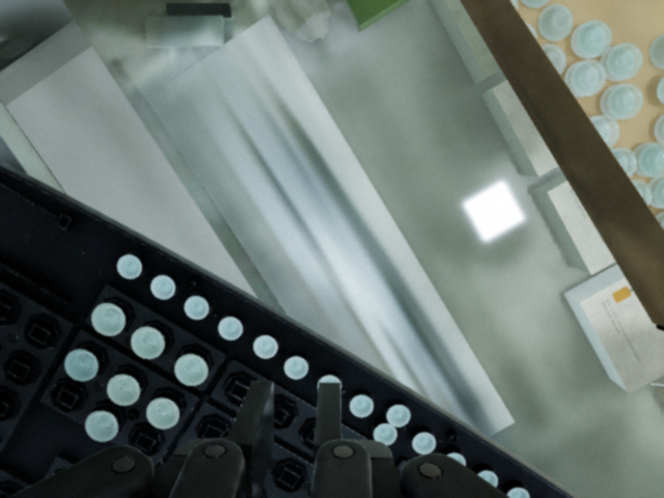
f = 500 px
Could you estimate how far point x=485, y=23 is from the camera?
18.2 cm.
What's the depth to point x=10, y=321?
20.6 cm.
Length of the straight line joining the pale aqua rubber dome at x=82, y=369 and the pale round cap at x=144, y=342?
2.9 cm.
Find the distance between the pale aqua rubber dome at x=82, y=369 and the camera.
20.6 cm.
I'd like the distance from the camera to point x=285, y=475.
21.7 cm.
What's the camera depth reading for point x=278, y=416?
21.3 cm.
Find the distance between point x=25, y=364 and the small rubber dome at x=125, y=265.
6.1 cm.
